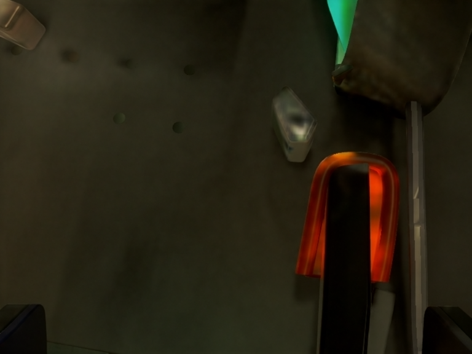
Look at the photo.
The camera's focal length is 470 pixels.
Relative to the end effector, pixel [132, 102] falls on the left.
To grasp pixel [467, 39], the jaws have to slide right.
My fingers reach pixel [168, 40] once I move 0.03 m to the left, 0.08 m up and 0.10 m forward.
